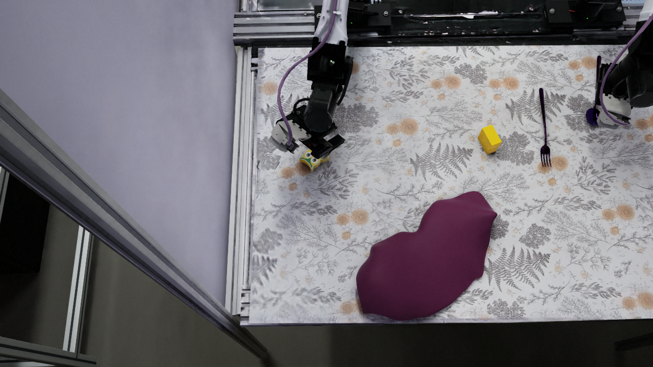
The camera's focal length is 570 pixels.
Q1. Which one's nearer, pixel (104, 284) or pixel (419, 255)?
A1. Pixel (419, 255).

Q2. Depth estimate for pixel (102, 266), please.
A2. Approx. 2.08 m.

Q3. Compute the depth of the yellow block located at (485, 132) in camera coordinates.
A3. Approx. 1.35 m.

Q4. Work out how far the dark purple fork located at (544, 151) is from the camera's viewpoint.
A4. Approx. 1.38 m.

Q5. Tell me if pixel (286, 352) is beyond 5 m from the camera. Answer yes or no.
A5. No.

Q6. hey which is further back, pixel (410, 229) or pixel (39, 242)
A6. Pixel (39, 242).

Q7. Depth estimate for pixel (605, 292), please.
A7. Approx. 1.26 m.

